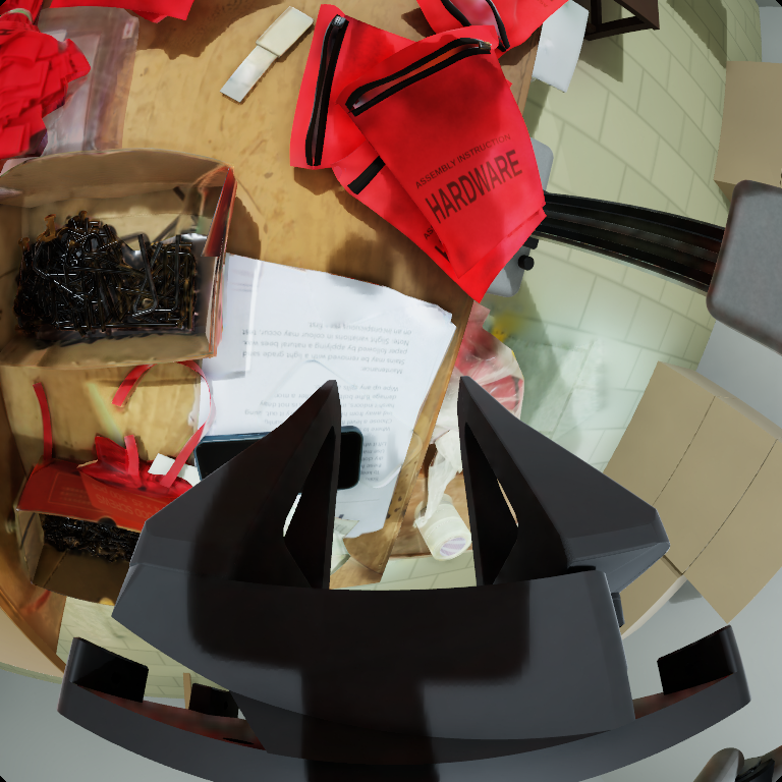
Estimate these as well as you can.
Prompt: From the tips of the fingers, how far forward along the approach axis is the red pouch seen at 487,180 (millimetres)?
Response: ~223 millimetres

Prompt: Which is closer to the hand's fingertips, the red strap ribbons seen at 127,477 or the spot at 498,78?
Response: the spot at 498,78

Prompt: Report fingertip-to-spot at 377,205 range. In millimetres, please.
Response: ~208 millimetres

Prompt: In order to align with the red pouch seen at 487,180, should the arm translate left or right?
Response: right

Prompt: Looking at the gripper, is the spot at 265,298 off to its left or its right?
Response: left

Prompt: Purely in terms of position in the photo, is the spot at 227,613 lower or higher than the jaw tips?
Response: lower

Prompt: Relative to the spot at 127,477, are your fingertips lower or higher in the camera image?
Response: higher

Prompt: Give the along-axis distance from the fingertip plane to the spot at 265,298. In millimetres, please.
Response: ~181 millimetres

